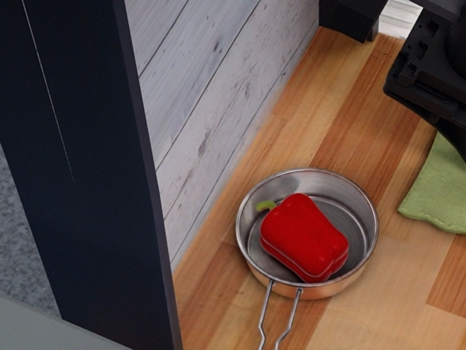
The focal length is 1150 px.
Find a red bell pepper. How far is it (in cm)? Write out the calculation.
Position in the image: (292, 246)
Opposite edges: (266, 200), (332, 274)
Size in the image = sqrt((332 - 266)^2 + (274 - 200)^2) = 99 px
Actual size ≈ 6.9 cm
Depth = focal length * actual size / size in the image = 1150 * 6.9 / 99 = 80.2 cm
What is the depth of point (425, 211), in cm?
81.7
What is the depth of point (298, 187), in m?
0.84
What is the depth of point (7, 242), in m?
1.56
